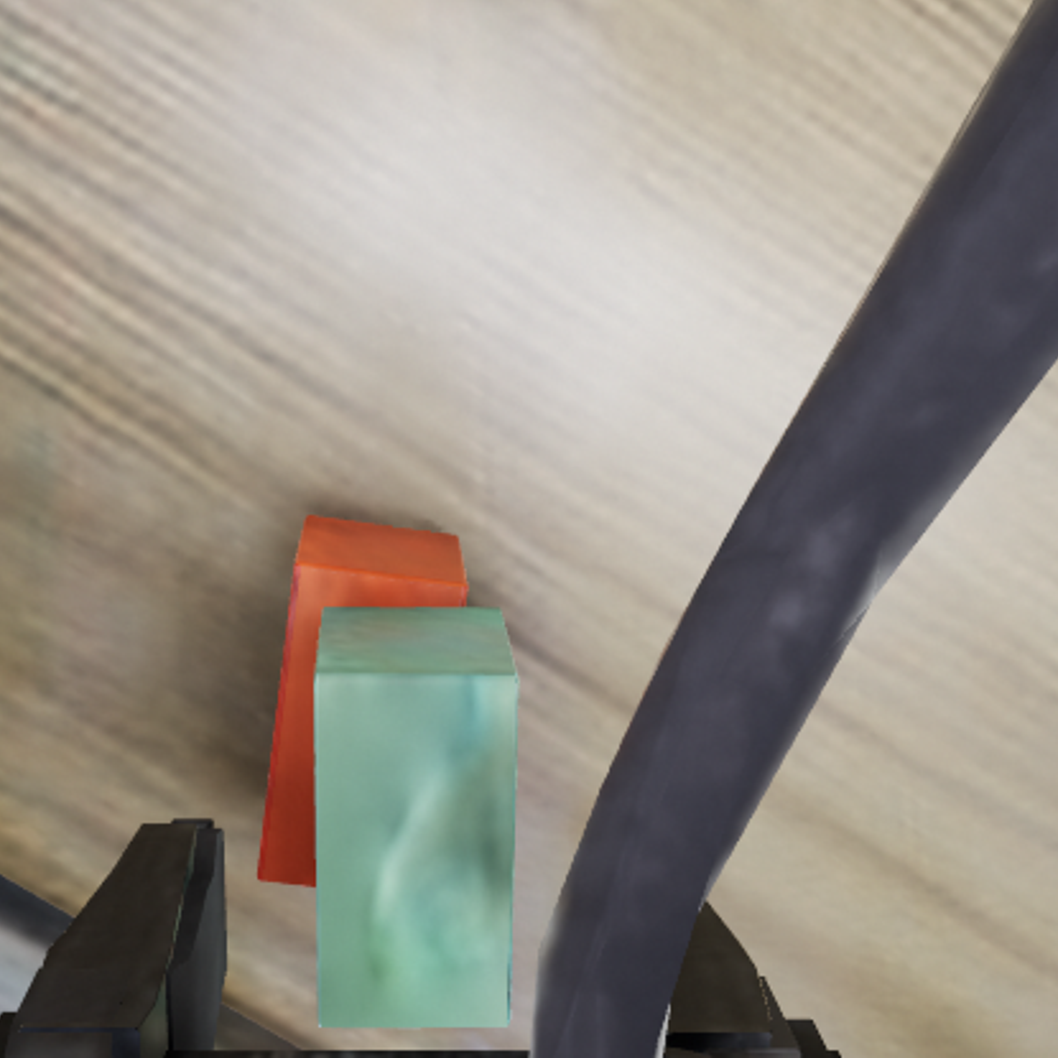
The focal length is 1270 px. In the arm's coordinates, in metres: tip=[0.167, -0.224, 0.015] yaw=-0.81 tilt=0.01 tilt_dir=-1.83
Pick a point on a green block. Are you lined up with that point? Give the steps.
Green block: at (449, 806)
Spot straight below the gripper: (405, 854)
Error right in the picture ≈ 0.006 m
Error up in the picture ≈ 0.008 m
Picture right, in the arm's axes = (cos(yaw), sin(yaw)) = (cos(-0.81), sin(-0.81)) = (0.689, -0.724)
Picture up, in the arm's axes = (-sin(yaw), cos(yaw)) = (0.724, 0.689)
Move = error right * picture right + error up * picture up = 0.006 * (0.689, -0.724) + 0.008 * (0.724, 0.689) = (0.010, 0.001) m
Target = tip + move = (0.167, -0.224) + (0.010, 0.001) = (0.177, -0.223) m
Distance to move = sqrt(0.010^2 + 0.001^2) = 0.010 m
Lined up (within 0.02 m)? 0.010 < 0.02, so yes
